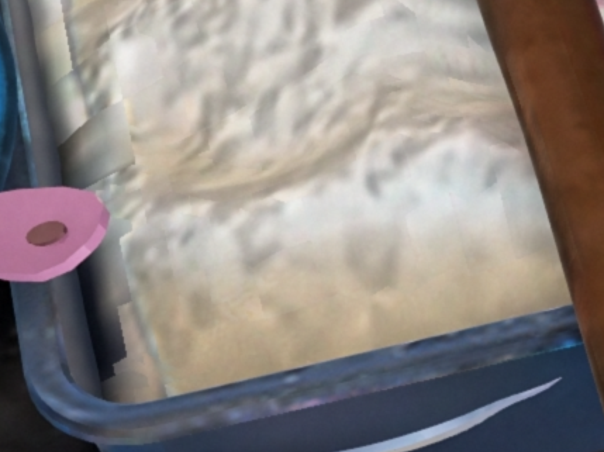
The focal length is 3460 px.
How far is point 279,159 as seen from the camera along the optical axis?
2.222ft

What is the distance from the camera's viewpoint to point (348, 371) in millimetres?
621

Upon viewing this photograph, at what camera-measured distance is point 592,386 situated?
0.644 metres

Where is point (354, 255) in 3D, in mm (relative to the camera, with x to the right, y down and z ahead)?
(10, 6, 657)

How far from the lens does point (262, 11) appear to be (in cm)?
69.2

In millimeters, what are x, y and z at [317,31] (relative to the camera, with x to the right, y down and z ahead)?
(3, -38, 683)

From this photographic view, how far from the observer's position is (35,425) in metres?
0.694

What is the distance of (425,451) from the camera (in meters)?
0.651

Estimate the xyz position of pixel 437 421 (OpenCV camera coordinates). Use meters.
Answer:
(0.025, 0.036, 0.644)

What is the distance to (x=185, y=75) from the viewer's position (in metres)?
0.697

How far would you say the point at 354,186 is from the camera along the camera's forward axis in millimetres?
661

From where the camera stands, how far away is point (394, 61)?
2.213 ft
